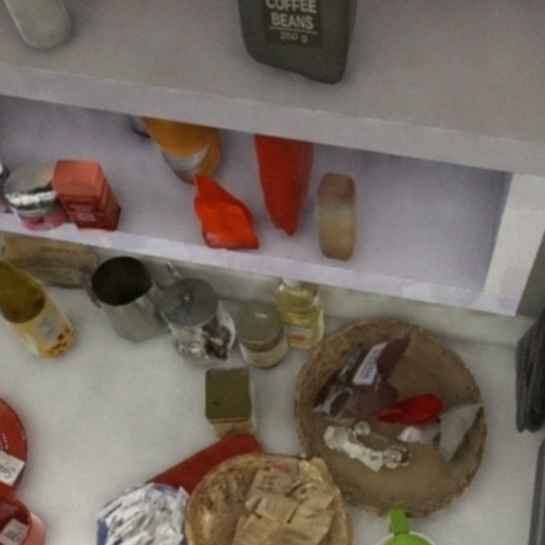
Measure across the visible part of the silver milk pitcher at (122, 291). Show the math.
Actual size ≈ 14.9 cm
Endpoints: (106, 261), (149, 339)
Apparent size = √((149 - 106)² + (339 - 261)²) = 89 px
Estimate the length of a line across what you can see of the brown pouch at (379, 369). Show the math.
Actual size ≈ 17.5 cm
Endpoints: (331, 421), (410, 337)
Apparent size = √((410 - 331)² + (421 - 337)²) = 115 px
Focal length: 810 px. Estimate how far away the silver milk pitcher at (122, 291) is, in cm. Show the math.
Distance = focal length × actual size / apparent size = 810 × 14.9 / 89 = 135.6 cm
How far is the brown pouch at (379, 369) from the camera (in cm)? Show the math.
Distance = focal length × actual size / apparent size = 810 × 17.5 / 115 = 123.3 cm
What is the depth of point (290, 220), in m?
0.85
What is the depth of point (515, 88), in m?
0.65
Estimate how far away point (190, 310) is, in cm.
125.6
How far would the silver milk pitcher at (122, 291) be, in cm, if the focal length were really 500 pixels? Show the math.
Distance = focal length × actual size / apparent size = 500 × 14.9 / 89 = 83.7 cm
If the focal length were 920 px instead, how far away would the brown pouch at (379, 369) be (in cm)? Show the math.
Distance = focal length × actual size / apparent size = 920 × 17.5 / 115 = 140.0 cm
